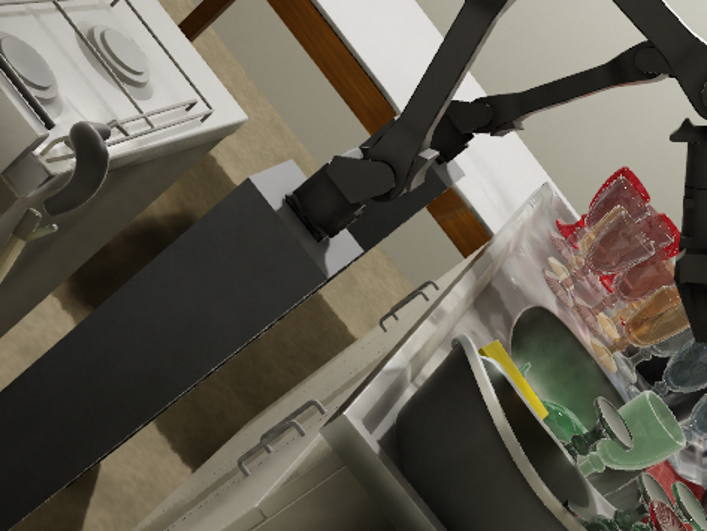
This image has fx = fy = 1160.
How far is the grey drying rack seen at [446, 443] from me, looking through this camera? About 1.09 meters.
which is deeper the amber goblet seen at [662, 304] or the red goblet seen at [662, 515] The amber goblet.
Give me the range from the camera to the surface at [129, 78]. About 1.44 meters.
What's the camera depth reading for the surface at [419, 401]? About 1.15 meters.
